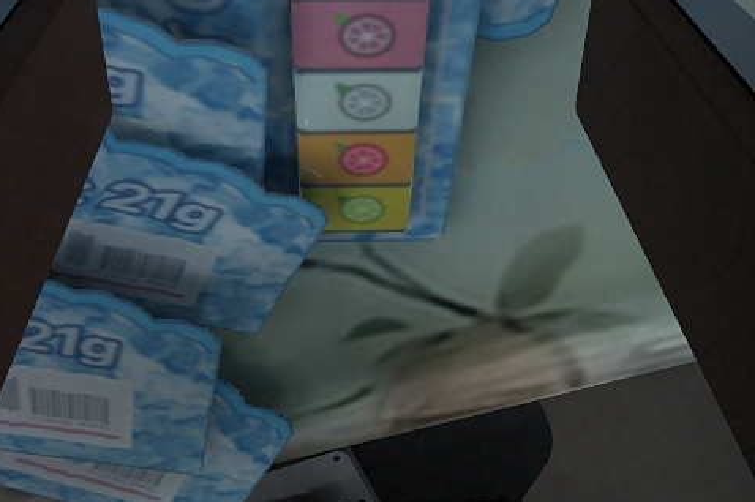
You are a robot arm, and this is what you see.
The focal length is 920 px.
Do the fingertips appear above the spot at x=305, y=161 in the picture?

yes

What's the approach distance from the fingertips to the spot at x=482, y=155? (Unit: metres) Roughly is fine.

about 0.11 m

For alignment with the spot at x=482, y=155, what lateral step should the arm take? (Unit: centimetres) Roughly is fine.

3 cm to the right

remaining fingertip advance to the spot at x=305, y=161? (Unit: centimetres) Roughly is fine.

about 9 cm

